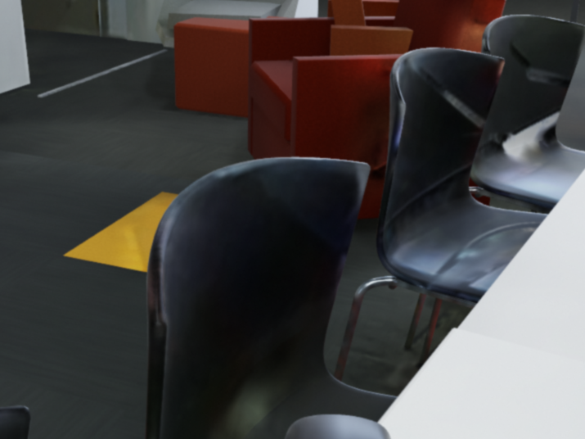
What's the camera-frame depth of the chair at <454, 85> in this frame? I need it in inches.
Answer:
I'd say 67.2 in.
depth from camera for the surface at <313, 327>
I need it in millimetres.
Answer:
Looks like 1142 mm.
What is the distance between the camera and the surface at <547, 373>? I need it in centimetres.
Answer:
It's 73.5 cm away.
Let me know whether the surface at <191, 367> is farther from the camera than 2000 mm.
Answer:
no
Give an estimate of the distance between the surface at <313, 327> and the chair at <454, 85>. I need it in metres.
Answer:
approx 0.755 m
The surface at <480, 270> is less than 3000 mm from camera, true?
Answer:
yes
